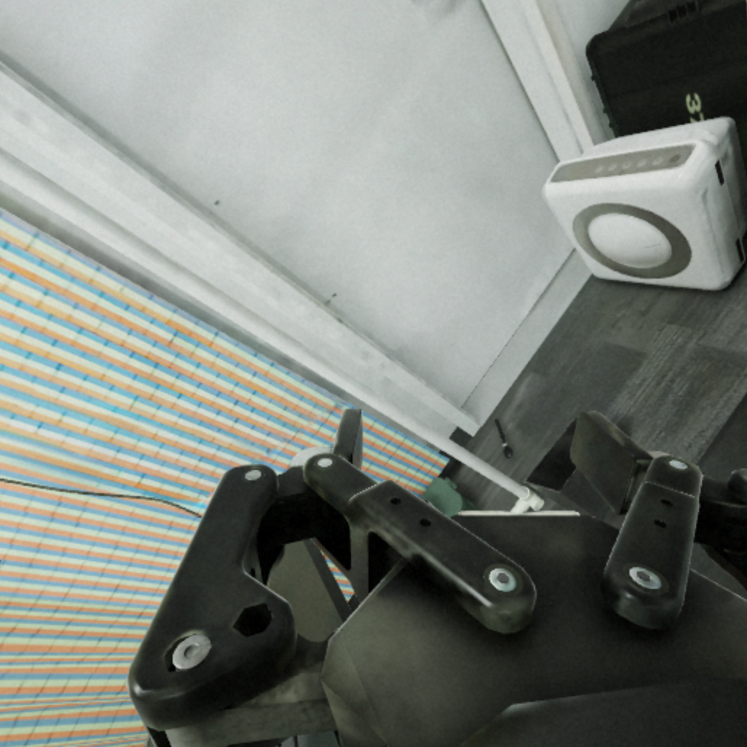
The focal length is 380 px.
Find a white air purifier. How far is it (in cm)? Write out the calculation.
Location: (647, 222)
Endpoints: (634, 133), (664, 285)
Span in pixels = sqrt((664 - 634)**2 + (285 - 133)**2) = 155 px
Actual span ~ 43.3 cm
Depth = focal length * actual span / span in pixels = 380 * 43.3 / 155 = 106.2 cm
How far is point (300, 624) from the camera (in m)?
0.408
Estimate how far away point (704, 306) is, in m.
1.120
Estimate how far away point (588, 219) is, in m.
1.112
